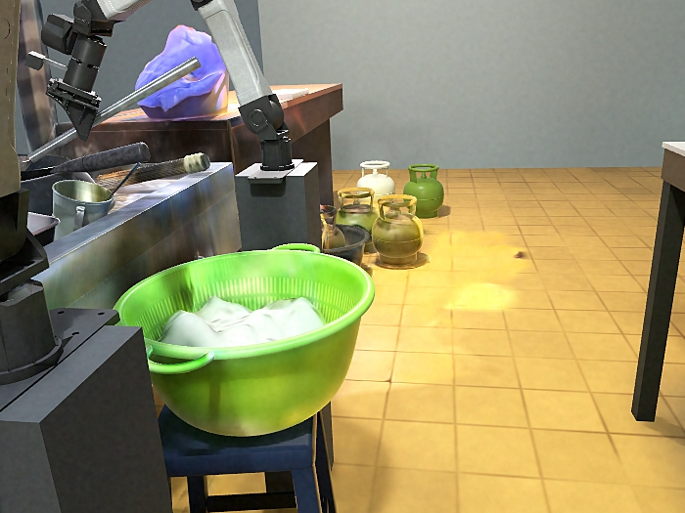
Comparing how far the gas cylinder seen at (393,237) and the black wok seen at (123,155) are from the camera, the farther is the gas cylinder.
The additional distance from the camera to the spot at (266,500), beyond the green plastic colander basket seen at (292,377), is 377mm.
Relative to the camera, the long silver metal ladle seen at (186,67) sits at a depth of 1276mm.
The camera is separated from the spot at (77,50) by 1183mm.
